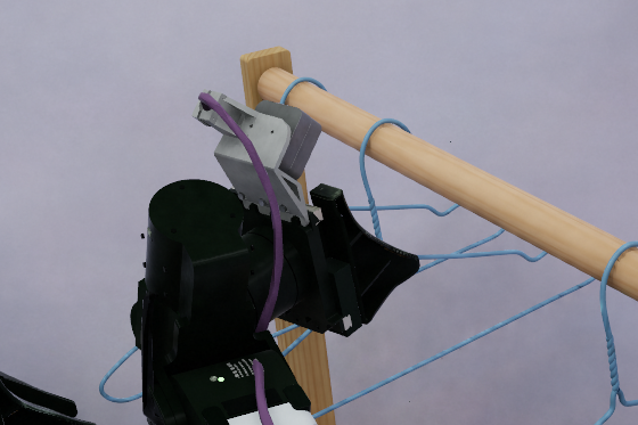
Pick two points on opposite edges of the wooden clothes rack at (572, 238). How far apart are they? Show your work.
Real size ≈ 2.9 cm
Edge pixels: (483, 218), (502, 180)
Size in the image = √((502 - 483)² + (218 - 180)²) = 42 px
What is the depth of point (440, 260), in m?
1.573
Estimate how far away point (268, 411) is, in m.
1.073
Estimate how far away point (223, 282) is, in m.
1.086
